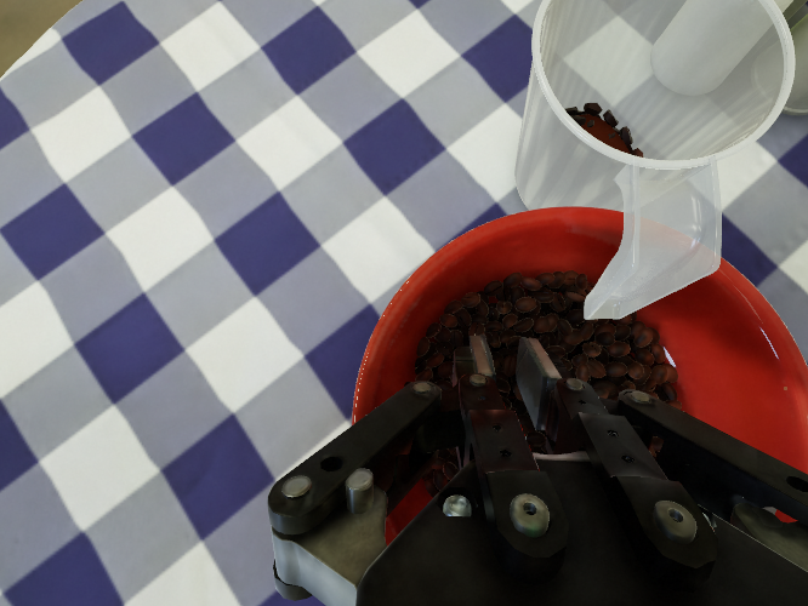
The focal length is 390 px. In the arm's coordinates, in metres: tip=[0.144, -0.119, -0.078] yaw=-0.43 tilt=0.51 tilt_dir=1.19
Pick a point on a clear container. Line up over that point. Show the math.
Clear container: pixel (612, 32)
Spot straight below the gripper: (497, 356)
Gap right in the picture ≈ 0.041 m
Gap up in the picture ≈ 0.136 m
Picture right, in the arm's axes = (cos(yaw), sin(yaw)) = (cos(-0.43), sin(-0.43)) = (0.909, -0.417)
Picture up, in the arm's axes = (-sin(yaw), cos(yaw)) = (0.417, 0.909)
Move = gap right × picture right + gap up × picture up = 0.041 × (0.909, -0.417) + 0.136 × (0.417, 0.909) = (0.094, 0.107) m
New position = tip + move = (0.144, -0.119) + (0.094, 0.107) = (0.238, -0.012) m
Distance to move = √(0.094² + 0.107²) = 0.142 m
Lined up to begin with (within 0.02 m)? 0.142 ≥ 0.02, so no
